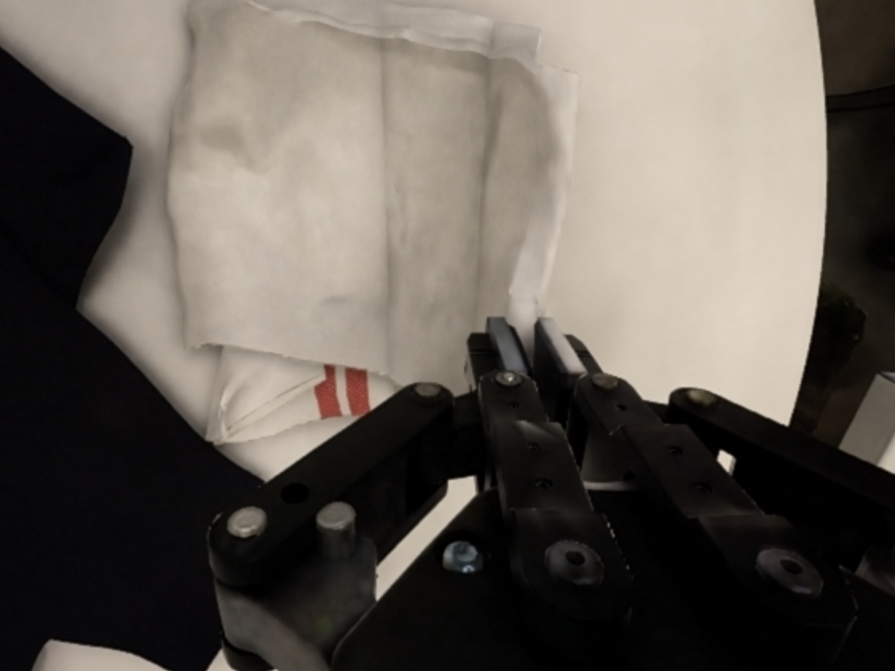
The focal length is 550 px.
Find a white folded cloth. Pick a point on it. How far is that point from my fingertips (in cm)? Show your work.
Where the fingertips would meet: pixel (516, 346), depth ≈ 16.7 cm
White folded cloth: pixel (377, 274), depth ≈ 23.6 cm
Ahead = object depth - fingertip depth = 23.6 - 16.7 = 6.9 cm
Right of the fingertips ≈ -4.4 cm
Down from the fingertips ≈ -2.6 cm
Straight-line distance = sqrt(ahead^2 + right^2 + down^2) = sqrt(6.9^2 + (-4.4)^2 + (-2.6)^2) = 8.6 cm
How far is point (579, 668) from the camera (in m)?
0.06
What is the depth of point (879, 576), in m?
0.08
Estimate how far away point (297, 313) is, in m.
0.24
